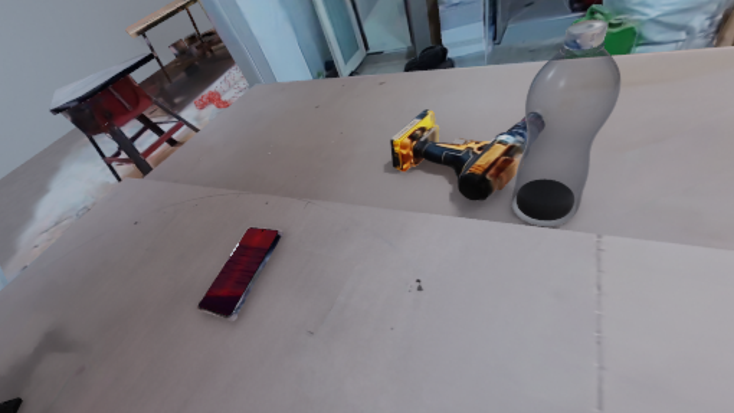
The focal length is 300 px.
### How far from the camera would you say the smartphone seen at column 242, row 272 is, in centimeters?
47.9

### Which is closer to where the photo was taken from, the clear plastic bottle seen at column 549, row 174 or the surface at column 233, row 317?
clear plastic bottle seen at column 549, row 174

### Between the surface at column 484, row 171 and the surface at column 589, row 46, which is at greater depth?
surface at column 484, row 171

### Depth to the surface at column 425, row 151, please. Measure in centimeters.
54.7

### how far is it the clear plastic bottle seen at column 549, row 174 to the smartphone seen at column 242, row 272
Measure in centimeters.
46.4

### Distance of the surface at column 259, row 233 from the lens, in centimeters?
53.1

